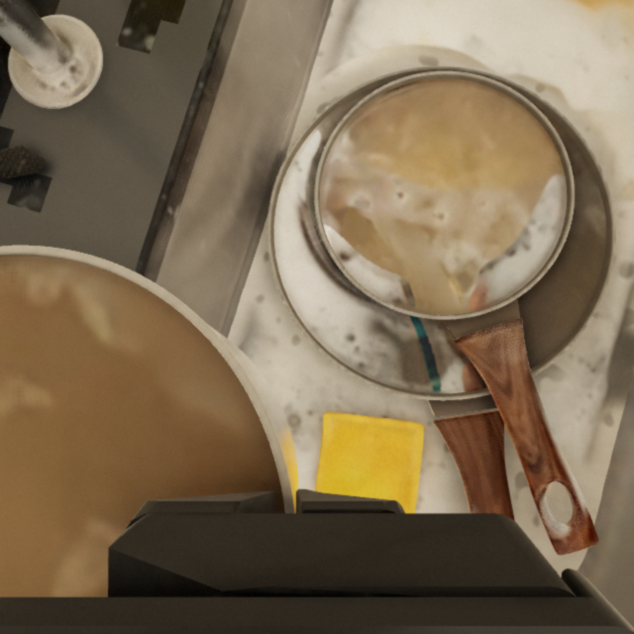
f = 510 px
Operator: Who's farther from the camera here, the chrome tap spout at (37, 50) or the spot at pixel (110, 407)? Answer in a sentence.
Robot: That's the chrome tap spout at (37, 50).
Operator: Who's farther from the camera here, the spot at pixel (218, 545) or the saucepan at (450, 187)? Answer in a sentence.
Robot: That's the saucepan at (450, 187).
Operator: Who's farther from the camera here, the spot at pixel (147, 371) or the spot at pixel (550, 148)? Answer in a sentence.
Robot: That's the spot at pixel (550, 148).
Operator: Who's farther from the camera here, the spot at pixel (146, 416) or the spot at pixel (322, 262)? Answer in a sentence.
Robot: That's the spot at pixel (322, 262).
